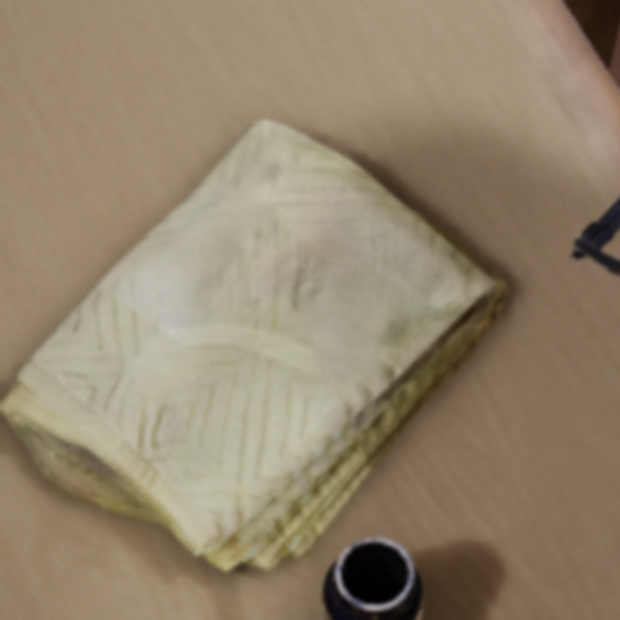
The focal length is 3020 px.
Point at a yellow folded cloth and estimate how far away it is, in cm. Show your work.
Pixel: (162, 363)
Endpoints: (119, 514), (385, 189)
Size in pixels = sqrt((385 - 119)^2 + (514 - 189)^2) = 420 px
Actual size ≈ 21.0 cm
Depth = focal length * actual size / size in pixels = 3020 * 21.0 / 420 = 151.0 cm
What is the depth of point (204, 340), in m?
1.482
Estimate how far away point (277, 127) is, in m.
1.556
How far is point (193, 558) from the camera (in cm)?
146.5
